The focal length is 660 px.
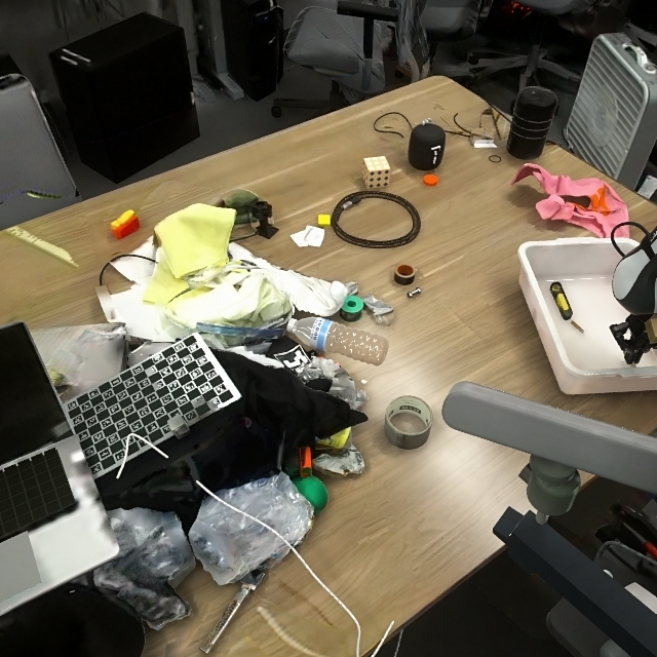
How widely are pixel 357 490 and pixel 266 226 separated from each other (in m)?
0.698

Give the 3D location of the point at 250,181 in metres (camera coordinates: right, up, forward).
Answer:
(-0.198, 0.377, 1.681)

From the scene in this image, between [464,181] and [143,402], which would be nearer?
[143,402]

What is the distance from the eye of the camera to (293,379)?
112.7 centimetres

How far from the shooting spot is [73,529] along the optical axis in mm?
919

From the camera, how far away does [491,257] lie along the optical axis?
150.2cm

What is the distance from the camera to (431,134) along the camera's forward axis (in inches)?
65.13

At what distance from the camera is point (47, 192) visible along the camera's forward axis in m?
1.625

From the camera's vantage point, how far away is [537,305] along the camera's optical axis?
52.07 inches

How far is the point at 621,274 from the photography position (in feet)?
3.300

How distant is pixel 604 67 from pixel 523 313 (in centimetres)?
184.2

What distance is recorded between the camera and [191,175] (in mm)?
1695

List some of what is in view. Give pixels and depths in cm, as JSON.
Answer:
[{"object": "chair", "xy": [326, 40], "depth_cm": 269.9}, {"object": "pale yellow cloth", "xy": [193, 226], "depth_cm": 134.9}]

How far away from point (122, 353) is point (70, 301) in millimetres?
289

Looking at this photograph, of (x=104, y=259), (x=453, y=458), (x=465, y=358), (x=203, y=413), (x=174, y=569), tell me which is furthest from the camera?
(x=104, y=259)

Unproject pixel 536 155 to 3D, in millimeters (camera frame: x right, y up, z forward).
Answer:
(554, 461, 1751)

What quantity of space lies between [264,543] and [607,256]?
0.951m

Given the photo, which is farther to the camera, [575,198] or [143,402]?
[575,198]
